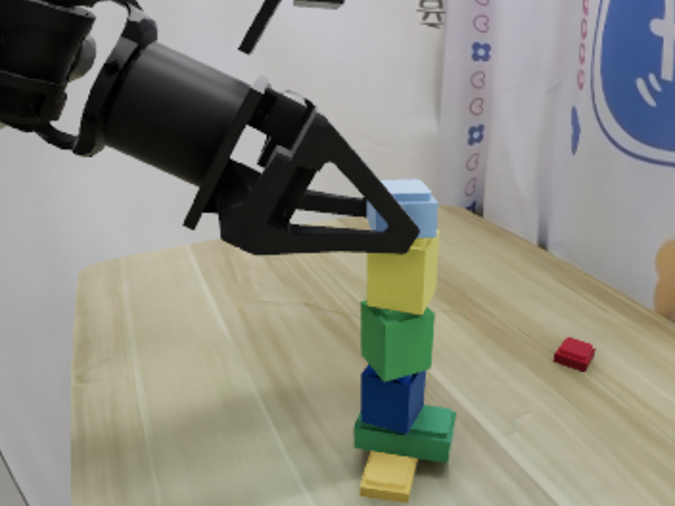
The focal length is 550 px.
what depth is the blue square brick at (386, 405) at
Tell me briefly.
It's roughly 12.7 inches from the lens.
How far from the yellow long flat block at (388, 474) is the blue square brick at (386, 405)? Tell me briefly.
They're about 1.8 inches apart.
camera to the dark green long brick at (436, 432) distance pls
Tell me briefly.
Somewhere near 12.8 inches.
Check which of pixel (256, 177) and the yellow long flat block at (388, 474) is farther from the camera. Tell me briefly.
The yellow long flat block at (388, 474) is further away.
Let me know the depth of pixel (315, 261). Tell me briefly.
Approximately 26.9 inches.
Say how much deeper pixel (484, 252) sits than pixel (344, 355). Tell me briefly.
Just about 8.8 inches.
